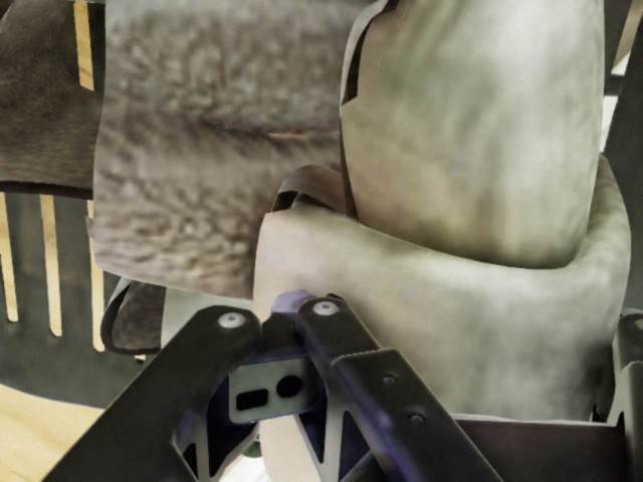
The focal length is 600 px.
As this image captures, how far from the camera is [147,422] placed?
0.088 m

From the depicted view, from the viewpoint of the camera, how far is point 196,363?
102 millimetres

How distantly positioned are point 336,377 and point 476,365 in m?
0.032

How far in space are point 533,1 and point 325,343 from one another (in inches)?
2.92

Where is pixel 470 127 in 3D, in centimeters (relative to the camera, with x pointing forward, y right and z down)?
(11.7, 2.9, -2.2)

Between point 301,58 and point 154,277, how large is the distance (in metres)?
0.073

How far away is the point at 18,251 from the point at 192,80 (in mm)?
248

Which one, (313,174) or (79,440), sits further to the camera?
(313,174)

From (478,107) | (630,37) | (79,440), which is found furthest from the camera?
(630,37)

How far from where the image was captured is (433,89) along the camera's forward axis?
0.397ft

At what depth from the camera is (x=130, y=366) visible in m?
0.393

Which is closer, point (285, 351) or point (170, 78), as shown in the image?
point (285, 351)

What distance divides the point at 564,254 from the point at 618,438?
38mm

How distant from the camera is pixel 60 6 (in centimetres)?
28.2

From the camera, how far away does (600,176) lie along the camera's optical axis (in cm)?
14.3

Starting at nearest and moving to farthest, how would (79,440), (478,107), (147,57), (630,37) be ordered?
(79,440) → (478,107) → (147,57) → (630,37)

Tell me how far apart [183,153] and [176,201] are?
0.050 feet

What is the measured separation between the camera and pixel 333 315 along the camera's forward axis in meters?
0.118

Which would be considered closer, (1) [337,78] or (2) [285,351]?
(2) [285,351]

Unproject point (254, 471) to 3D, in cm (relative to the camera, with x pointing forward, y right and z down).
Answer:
(104.0, -11.6, 40.0)

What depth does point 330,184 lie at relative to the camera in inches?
6.59

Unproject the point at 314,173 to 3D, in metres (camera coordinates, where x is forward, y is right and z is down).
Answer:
(0.171, -0.002, -0.019)

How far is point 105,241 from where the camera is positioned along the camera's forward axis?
0.153 meters
